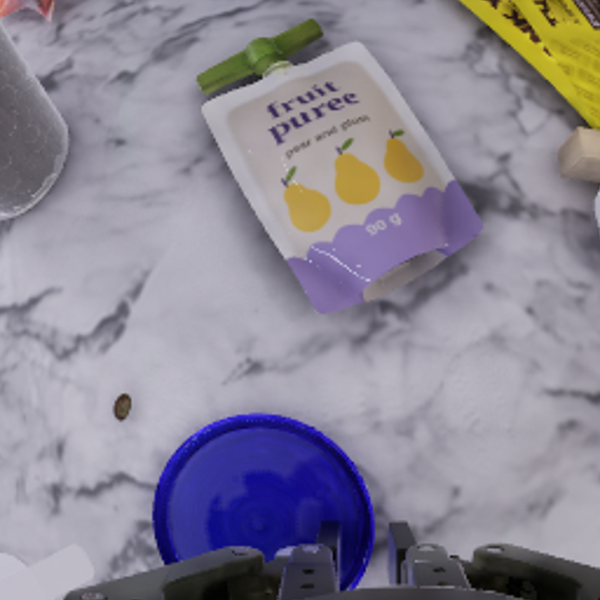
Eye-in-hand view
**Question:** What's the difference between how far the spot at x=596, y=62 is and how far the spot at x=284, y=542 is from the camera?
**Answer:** roughly 0.030 meters

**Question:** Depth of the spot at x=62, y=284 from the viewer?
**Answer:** roughly 0.208 meters

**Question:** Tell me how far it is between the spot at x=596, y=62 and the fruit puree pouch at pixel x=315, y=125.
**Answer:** roughly 0.155 meters

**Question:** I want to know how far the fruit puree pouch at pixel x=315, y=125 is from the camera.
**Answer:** roughly 0.184 meters

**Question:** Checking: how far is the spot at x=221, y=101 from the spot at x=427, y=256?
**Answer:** roughly 0.110 meters

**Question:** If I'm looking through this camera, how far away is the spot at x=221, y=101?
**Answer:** roughly 0.203 meters

